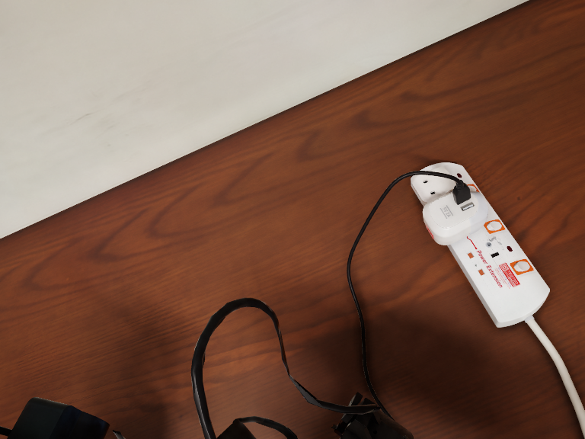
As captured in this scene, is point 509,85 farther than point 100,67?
Yes

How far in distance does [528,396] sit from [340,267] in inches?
9.41

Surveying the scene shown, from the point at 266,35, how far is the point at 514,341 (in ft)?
1.525

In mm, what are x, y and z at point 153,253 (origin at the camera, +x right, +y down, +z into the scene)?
(-194, 47, 686)

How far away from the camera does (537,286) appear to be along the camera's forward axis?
0.505 m

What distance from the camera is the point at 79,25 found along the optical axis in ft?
1.801

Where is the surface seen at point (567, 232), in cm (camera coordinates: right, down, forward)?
(30.6, 1.4, 54.7)

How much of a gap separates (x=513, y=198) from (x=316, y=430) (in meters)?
0.349

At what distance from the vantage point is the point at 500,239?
0.536 meters

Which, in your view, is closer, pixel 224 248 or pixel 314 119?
pixel 224 248

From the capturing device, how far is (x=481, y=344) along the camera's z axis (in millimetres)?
516

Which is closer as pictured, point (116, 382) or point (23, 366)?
point (116, 382)

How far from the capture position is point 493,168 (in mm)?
607

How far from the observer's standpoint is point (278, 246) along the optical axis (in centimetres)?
63.7

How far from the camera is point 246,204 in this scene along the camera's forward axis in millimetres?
682

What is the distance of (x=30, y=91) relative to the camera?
595mm

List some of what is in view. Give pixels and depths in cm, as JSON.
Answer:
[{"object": "black cable", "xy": [354, 245], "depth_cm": 54.0}, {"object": "black plug", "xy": [464, 194], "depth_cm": 51.7}, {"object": "white power cord", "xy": [557, 360], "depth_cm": 48.4}, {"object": "white power adapter", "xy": [439, 222], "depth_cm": 52.8}, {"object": "white socket", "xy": [496, 281], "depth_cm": 51.6}]

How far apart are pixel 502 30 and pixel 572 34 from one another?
9.0 centimetres
